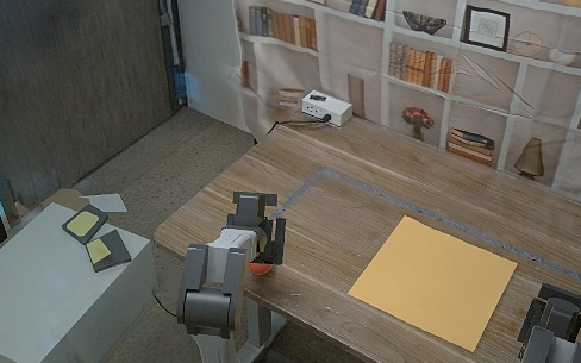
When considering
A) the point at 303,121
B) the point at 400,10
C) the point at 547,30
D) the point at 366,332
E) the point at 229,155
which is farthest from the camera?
the point at 229,155

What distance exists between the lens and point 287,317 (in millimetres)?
1526

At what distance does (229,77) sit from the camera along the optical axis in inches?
89.40

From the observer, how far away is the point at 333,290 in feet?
5.13

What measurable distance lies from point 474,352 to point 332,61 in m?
0.94

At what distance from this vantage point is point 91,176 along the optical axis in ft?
10.47

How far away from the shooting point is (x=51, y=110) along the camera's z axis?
2900 millimetres

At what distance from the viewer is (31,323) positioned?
221.1 centimetres

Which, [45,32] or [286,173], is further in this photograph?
[45,32]

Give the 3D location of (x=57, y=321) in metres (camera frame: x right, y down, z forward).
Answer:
(-0.758, 0.457, 2.215)

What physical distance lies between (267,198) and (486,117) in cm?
72.2

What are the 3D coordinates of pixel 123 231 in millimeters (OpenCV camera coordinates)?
(-621, 186, 2530)

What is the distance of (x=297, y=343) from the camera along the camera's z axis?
2492 mm

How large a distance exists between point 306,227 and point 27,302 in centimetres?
111.1

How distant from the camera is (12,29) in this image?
2585 millimetres

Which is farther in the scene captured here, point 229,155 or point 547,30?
point 229,155

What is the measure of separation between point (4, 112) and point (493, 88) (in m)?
1.90

